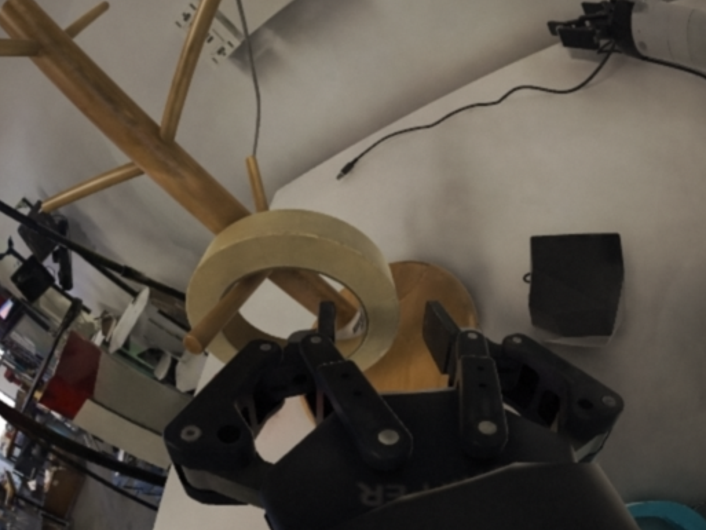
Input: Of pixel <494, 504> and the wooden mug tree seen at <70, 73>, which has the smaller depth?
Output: pixel <494, 504>
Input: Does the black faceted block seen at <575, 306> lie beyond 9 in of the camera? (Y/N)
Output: N
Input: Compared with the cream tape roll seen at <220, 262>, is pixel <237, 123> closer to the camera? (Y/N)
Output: N
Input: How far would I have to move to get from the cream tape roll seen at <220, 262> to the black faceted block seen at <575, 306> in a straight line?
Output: roughly 17.4 cm
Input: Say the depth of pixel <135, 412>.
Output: roughly 75.5 cm
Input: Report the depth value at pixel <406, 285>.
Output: roughly 27.3 cm
